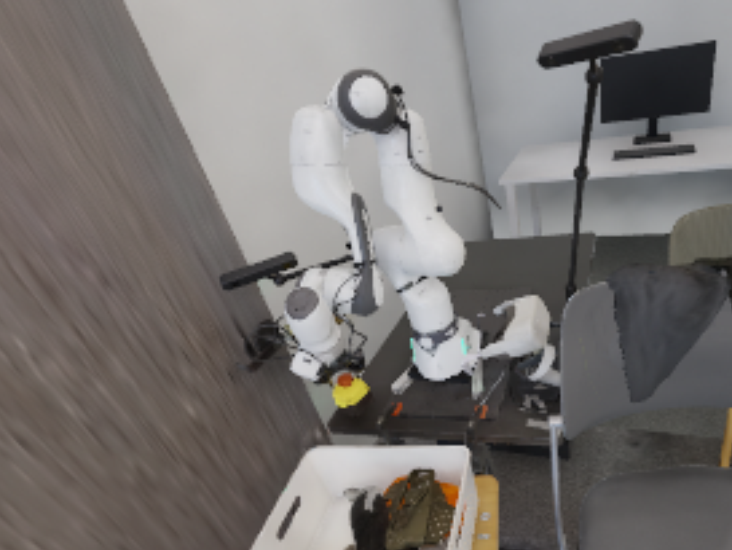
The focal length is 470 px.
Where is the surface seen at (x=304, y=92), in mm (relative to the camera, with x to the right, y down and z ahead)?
(-166, -630, 1822)

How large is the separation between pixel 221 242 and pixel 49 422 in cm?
49.2

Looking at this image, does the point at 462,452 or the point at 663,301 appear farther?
the point at 462,452

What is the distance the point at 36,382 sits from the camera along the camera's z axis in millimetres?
952

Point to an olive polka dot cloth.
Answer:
(411,516)

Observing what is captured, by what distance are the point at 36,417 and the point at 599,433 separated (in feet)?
5.935

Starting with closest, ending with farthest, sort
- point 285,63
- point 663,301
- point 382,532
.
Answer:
point 663,301
point 382,532
point 285,63

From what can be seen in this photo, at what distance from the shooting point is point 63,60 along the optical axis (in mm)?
997

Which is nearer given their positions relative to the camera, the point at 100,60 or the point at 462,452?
the point at 462,452

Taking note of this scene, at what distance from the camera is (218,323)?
4.046ft

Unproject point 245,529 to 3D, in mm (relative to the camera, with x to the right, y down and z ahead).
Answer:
(-293, 696, 1294)

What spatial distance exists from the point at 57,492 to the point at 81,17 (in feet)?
2.822

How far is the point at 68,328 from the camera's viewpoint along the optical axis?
0.992 meters

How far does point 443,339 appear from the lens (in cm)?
112.5

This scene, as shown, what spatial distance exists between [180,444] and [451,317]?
68.8cm

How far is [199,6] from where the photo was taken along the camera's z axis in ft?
4.831

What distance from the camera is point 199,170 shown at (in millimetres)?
1197

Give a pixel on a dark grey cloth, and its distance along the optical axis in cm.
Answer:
[663,299], 67.0 cm

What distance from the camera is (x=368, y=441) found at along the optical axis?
2.113 meters
